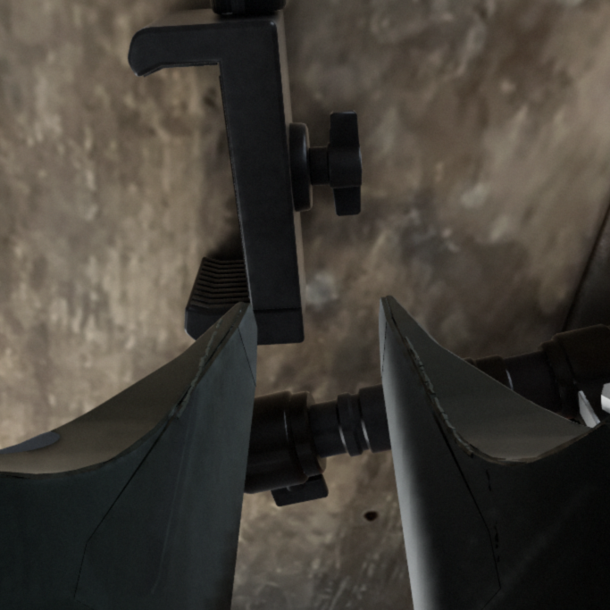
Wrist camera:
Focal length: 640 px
How far away from the viewer does the small black wing screw at (340, 160) sit? Give it in millimetres.
159 mm
How far away from the viewer does the black phone clamp at (174, 41) sit? Give it in millimetres.
136 mm
How far away from the viewer does the spot at pixel (388, 440) sit? Give it in millimetres.
191 mm
How far away from the viewer does the spot at pixel (238, 498) sit? Give it in millimetres.
126 mm
How far away from the viewer does the spot at pixel (28, 391) sit? Give it in millimetres.
228 mm
